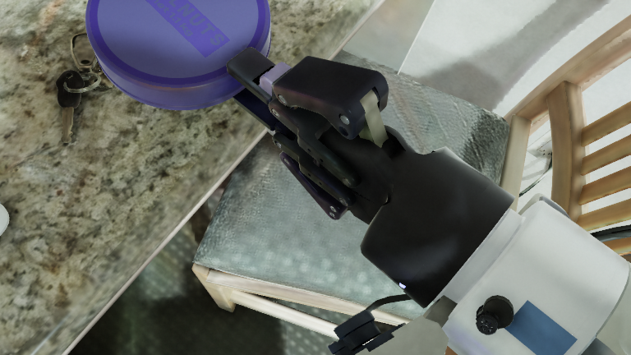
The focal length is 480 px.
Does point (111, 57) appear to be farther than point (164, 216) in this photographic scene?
No

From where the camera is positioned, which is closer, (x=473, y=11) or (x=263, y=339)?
(x=473, y=11)

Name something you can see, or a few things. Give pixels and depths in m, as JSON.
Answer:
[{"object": "small keys", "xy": [72, 96], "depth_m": 0.370}]

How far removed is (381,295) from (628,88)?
56.3 cm

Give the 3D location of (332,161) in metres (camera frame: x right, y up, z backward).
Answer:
(0.009, 0.008, -0.253)

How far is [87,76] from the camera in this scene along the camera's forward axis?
0.380 meters

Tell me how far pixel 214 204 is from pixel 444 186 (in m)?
1.182

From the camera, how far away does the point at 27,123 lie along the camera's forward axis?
0.366 meters

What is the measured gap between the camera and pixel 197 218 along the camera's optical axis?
1.335 meters

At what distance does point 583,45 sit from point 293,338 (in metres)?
0.935

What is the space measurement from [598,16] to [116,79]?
0.763 meters

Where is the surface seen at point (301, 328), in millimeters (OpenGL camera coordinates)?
(-38, -399, -1265)

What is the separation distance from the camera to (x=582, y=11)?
76.9 cm

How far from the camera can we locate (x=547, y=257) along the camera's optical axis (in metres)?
0.206

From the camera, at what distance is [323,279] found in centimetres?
69.7

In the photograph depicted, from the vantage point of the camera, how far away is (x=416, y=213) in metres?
0.224

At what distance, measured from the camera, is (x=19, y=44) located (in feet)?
1.276

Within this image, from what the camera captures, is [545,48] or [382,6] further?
[382,6]
